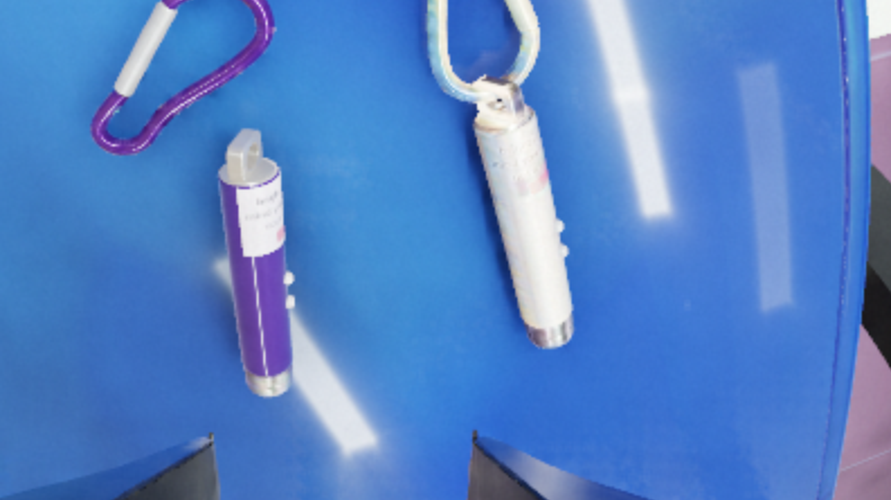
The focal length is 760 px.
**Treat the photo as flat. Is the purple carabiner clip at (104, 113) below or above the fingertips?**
above

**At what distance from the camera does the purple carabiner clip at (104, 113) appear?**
14.4 cm

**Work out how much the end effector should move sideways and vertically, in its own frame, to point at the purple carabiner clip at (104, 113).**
left: 4.8 cm, then up: 6.7 cm

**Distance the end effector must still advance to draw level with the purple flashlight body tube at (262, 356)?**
3.7 cm

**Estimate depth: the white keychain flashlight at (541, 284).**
16.8 cm

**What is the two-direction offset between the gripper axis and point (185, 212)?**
left: 3.5 cm, then up: 4.3 cm

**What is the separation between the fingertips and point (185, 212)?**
6.7 cm

